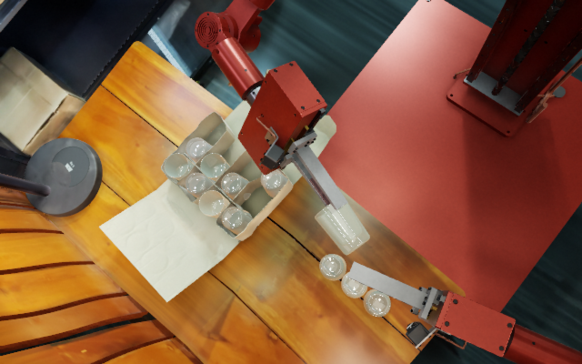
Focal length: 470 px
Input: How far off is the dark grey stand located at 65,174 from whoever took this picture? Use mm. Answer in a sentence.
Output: By my estimate, the dark grey stand located at 65,174 is 980 millimeters from the camera.
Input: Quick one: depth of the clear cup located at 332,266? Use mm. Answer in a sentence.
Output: The z-distance from the camera to the clear cup located at 332,266 is 820 millimeters.
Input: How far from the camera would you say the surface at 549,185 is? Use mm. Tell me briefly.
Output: The scene depth at the surface at 549,185 is 1017 millimeters.
